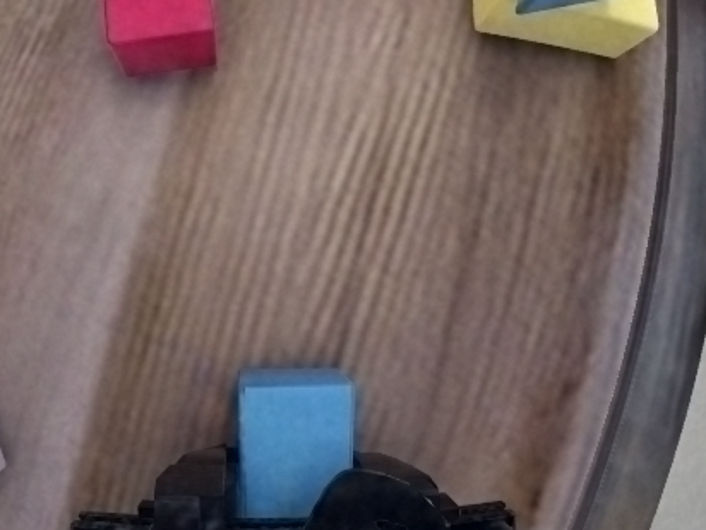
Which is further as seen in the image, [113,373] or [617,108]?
[617,108]

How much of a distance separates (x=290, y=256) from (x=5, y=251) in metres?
0.09

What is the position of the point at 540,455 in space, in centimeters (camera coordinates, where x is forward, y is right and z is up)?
(19.3, 6.6, -6.5)

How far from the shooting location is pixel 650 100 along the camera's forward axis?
206 mm

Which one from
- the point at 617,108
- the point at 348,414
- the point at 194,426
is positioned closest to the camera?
the point at 348,414

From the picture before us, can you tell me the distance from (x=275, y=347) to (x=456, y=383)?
59 mm

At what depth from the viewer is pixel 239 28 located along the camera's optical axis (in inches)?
7.02

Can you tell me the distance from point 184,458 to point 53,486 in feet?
0.19

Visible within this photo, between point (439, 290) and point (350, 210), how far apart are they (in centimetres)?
3.8

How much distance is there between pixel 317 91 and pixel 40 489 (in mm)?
156

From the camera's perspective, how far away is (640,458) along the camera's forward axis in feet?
0.62

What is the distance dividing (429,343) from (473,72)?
0.09 meters

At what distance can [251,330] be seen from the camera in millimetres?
176

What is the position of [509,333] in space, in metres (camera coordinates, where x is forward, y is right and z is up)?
(0.191, 0.052, -0.023)

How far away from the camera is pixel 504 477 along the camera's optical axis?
0.19 m

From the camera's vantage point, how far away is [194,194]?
0.17 m

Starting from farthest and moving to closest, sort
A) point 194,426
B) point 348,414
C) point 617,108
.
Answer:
point 617,108 > point 194,426 > point 348,414

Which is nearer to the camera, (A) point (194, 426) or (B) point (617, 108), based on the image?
(A) point (194, 426)

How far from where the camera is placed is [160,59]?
160mm

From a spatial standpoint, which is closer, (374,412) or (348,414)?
(348,414)

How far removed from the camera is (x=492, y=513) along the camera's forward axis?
13.0cm

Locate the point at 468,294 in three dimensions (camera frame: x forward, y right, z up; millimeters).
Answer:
(189, 37, -10)

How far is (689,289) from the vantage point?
0.20 m
